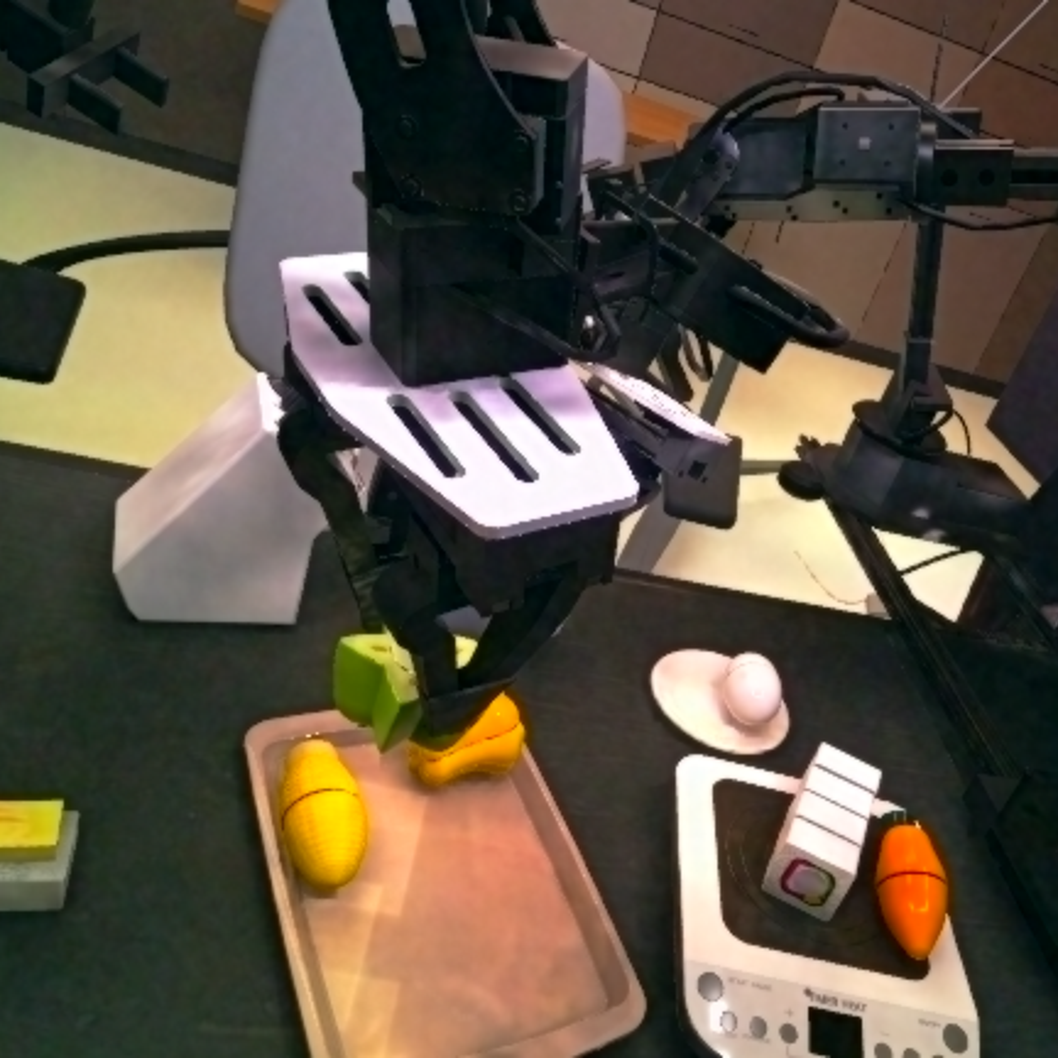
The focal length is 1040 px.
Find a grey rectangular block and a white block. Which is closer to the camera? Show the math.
Grey rectangular block: at (45, 882), depth ≈ 42.7 cm
White block: at (236, 535), depth ≈ 58.2 cm
Comparison: 42.7 < 58.2
Closer to the camera: grey rectangular block
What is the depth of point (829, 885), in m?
0.519
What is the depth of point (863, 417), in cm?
100.7
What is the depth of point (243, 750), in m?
0.543
